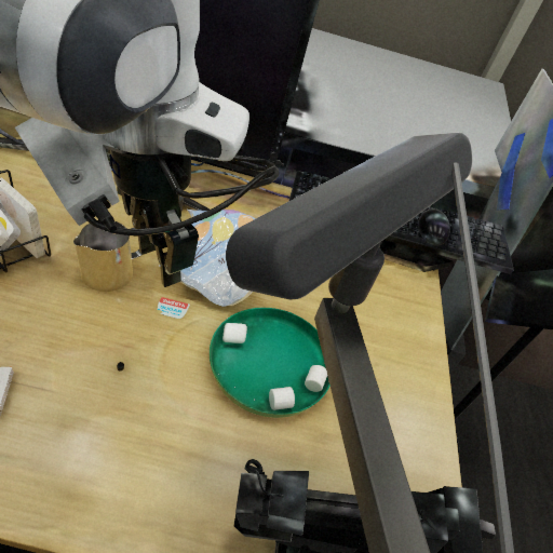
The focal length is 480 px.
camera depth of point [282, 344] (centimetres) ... 74
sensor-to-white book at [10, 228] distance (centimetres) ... 69
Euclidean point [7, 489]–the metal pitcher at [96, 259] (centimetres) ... 31
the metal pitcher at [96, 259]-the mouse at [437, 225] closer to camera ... metal pitcher
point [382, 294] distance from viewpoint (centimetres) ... 87
